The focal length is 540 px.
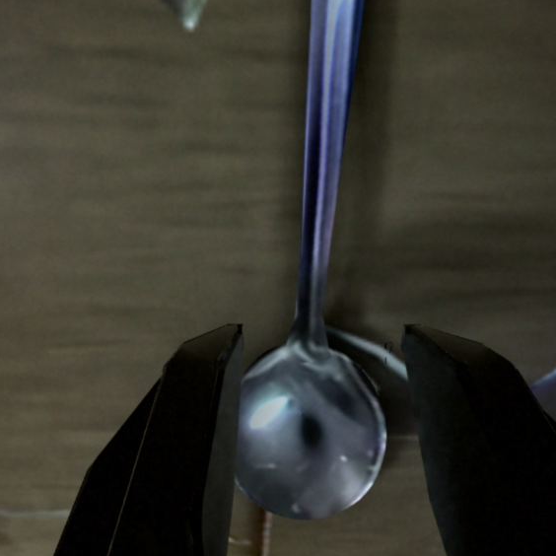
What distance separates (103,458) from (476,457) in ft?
0.154

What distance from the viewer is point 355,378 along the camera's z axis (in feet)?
0.443

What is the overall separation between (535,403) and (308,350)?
2.56 inches

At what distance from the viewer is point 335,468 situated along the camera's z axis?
151 millimetres

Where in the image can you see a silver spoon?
(300,426)

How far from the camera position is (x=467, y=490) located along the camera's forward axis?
7.0cm

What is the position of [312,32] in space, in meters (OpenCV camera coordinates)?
(0.006, -0.046, 0.100)

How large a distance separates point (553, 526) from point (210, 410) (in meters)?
0.039

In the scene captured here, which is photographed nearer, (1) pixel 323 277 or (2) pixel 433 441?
(2) pixel 433 441

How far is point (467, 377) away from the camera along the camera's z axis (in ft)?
0.237

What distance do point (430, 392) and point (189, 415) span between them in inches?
1.62

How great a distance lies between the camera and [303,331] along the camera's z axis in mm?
124

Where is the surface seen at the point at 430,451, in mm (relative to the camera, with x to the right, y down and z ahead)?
(25, 28, 86)

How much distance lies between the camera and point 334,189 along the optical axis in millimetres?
109

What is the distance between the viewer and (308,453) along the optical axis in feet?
0.499

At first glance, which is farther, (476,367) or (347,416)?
(347,416)

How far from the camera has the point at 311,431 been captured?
15.1cm

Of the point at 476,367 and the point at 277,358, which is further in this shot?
the point at 277,358
